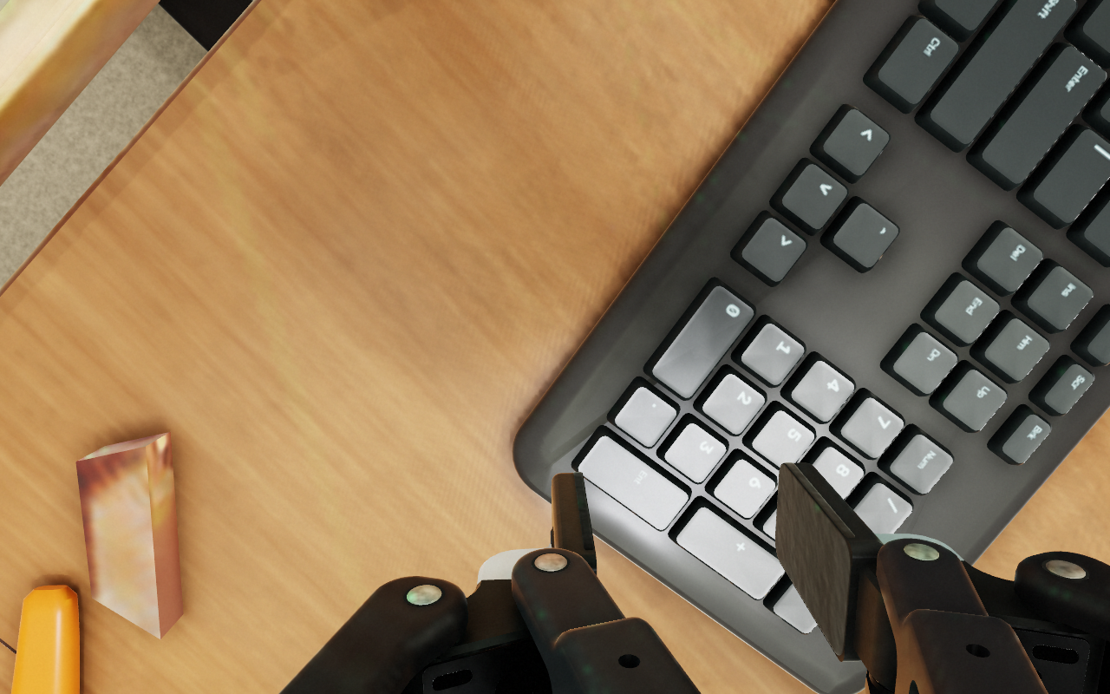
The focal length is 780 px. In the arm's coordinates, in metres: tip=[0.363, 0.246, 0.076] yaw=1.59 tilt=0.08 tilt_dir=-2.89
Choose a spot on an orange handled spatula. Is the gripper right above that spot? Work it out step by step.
Orange handled spatula: at (48, 635)
Spot straight below the gripper: (637, 415)
Gap right in the image ≈ -0.191 m
Gap up in the image ≈ -0.072 m
Image right, in the arm's axes = (cos(yaw), sin(yaw)) = (cos(1.59), sin(1.59)) = (-0.019, 1.000)
Image up, in the arm's axes = (-sin(yaw), cos(yaw)) = (-1.000, -0.019)
Move = gap right × image right + gap up × image up = -0.191 × (-0.019, 1.000) + (-0.072) × (-1.000, -0.019) = (0.076, -0.190) m
Goal = tip + move = (0.363, 0.246) + (0.076, -0.190) = (0.439, 0.056) m
Length of the move = √(0.076² + (-0.190)²) = 0.205 m
Lined up (within 0.02 m)? 0.205 ≥ 0.02, so no
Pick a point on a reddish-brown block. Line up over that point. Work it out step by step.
Reddish-brown block: at (118, 563)
Spot straight below the gripper: (637, 415)
Gap right in the image ≈ -0.164 m
Gap up in the image ≈ -0.046 m
Image right, in the arm's axes = (cos(yaw), sin(yaw)) = (cos(1.59), sin(1.59)) = (-0.019, 1.000)
Image up, in the arm's axes = (-sin(yaw), cos(yaw)) = (-1.000, -0.019)
Move = gap right × image right + gap up × image up = -0.164 × (-0.019, 1.000) + (-0.046) × (-1.000, -0.019) = (0.049, -0.163) m
Goal = tip + move = (0.363, 0.246) + (0.049, -0.163) = (0.412, 0.083) m
Length of the move = √(0.049² + (-0.163)²) = 0.170 m
Lined up before the move (within 0.02 m)? 0.170 ≥ 0.02, so no
